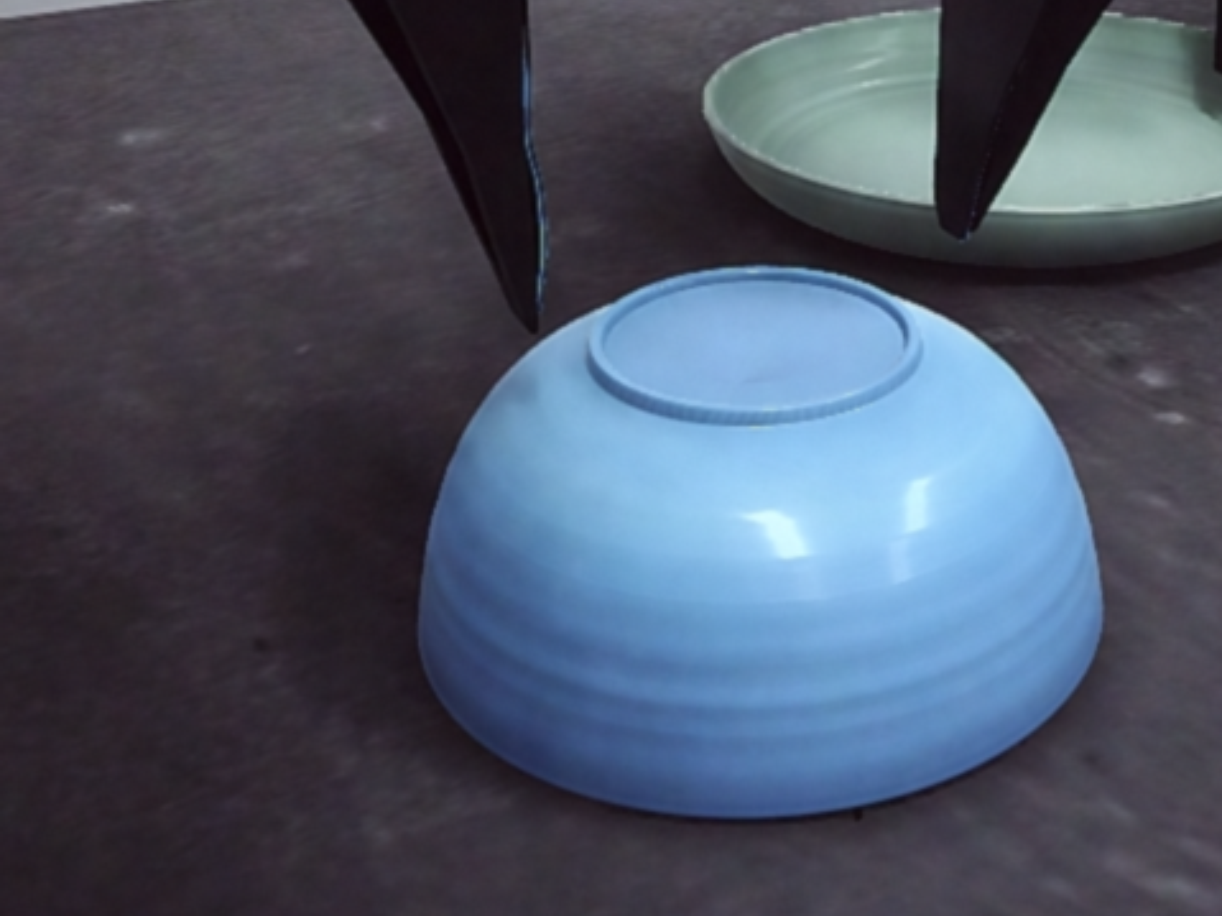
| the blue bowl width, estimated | 4.8 in. |
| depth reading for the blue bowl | 11.5 in. |
